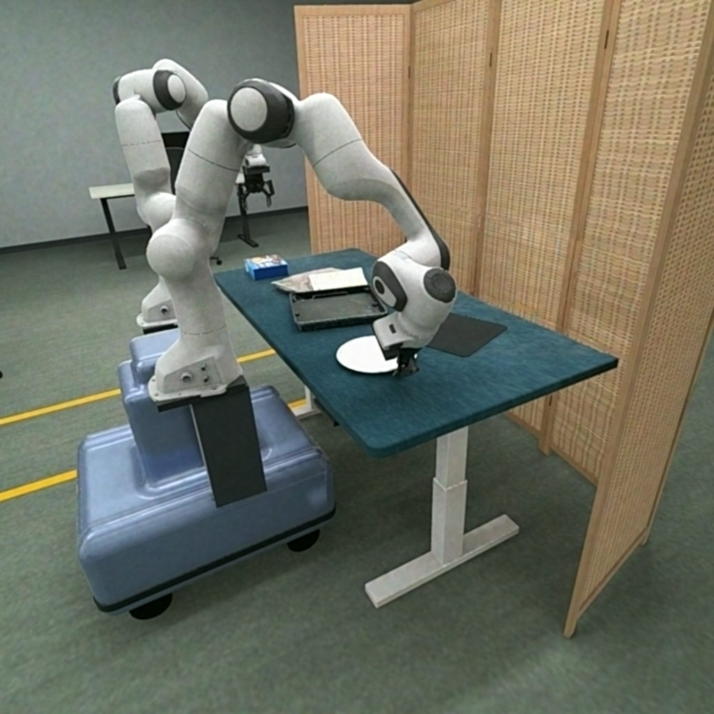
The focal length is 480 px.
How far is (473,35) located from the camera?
5.890ft

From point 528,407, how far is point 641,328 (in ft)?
3.895

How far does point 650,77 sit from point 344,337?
1.064 metres

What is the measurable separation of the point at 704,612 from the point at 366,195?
58.03 inches

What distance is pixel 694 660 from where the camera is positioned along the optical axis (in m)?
1.238

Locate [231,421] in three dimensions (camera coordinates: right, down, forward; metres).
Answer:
(-0.314, 0.161, 1.197)

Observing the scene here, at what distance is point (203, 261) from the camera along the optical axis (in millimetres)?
1002

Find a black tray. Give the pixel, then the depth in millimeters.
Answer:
[363, 306], 1609 millimeters

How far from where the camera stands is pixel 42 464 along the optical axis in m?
2.101

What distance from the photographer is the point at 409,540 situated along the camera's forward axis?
1631mm

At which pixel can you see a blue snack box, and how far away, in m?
(270, 270), 1.936 m

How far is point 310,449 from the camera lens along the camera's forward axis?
4.855 feet

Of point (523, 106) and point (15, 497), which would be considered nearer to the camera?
point (523, 106)

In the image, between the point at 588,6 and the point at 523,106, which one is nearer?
the point at 588,6

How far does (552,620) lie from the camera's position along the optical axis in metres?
1.354

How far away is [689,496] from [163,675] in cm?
182.3

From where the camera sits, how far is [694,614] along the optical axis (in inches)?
53.06

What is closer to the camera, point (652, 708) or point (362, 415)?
point (362, 415)

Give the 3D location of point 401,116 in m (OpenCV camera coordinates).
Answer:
(0.209, -1.114, 2.223)
